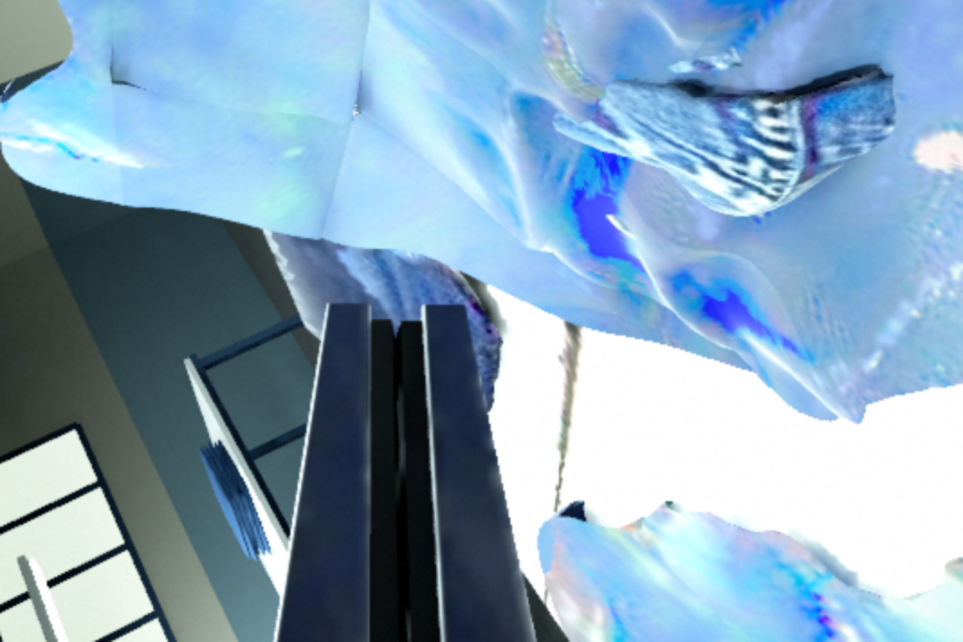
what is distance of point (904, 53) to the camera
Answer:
approx. 29 centimeters
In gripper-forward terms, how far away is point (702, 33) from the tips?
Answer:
approx. 21 centimeters
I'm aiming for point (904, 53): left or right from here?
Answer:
right
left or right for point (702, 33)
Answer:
right
